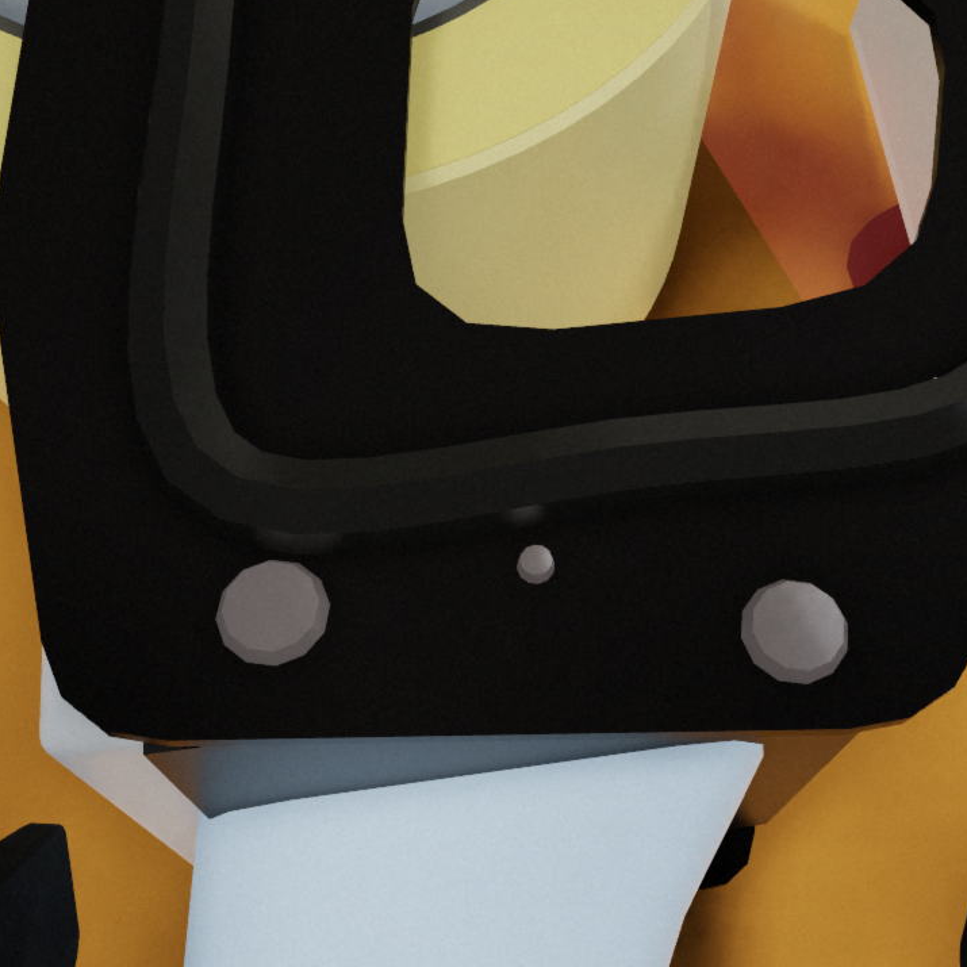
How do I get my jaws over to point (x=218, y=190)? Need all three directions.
23 mm to the left / 56 mm up / 16 mm forward

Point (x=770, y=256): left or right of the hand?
right

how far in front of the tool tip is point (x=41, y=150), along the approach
roughly 20 mm

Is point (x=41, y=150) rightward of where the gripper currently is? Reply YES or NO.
NO

